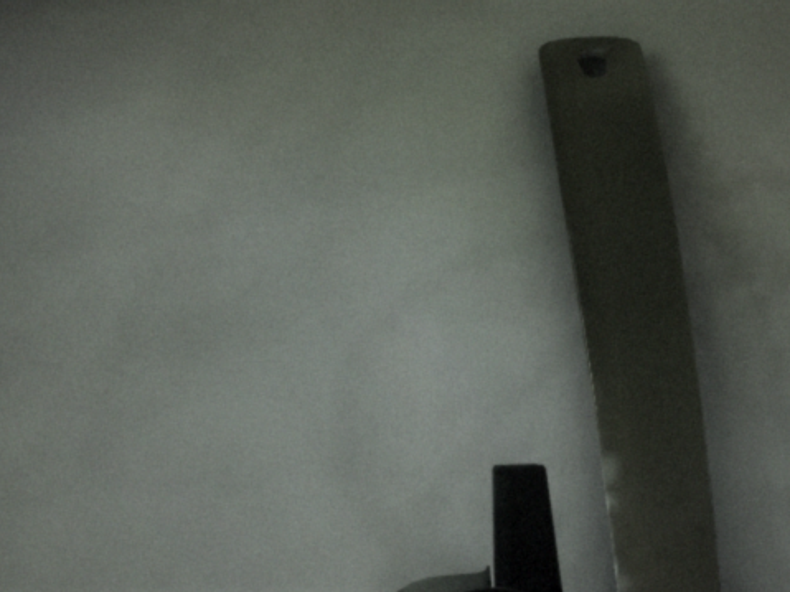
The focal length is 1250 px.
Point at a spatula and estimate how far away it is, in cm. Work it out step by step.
Position in the image: (627, 352)
Endpoints: (580, 325), (689, 309)
Size in pixels = sqrt((689 - 580)^2 + (325 - 309)^2) = 110 px
True size ≈ 1.9 cm
Depth = focal length * true size / size in pixels = 1250 * 1.9 / 110 = 21.6 cm
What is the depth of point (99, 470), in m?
0.21
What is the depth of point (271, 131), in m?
0.28
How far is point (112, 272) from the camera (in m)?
0.25
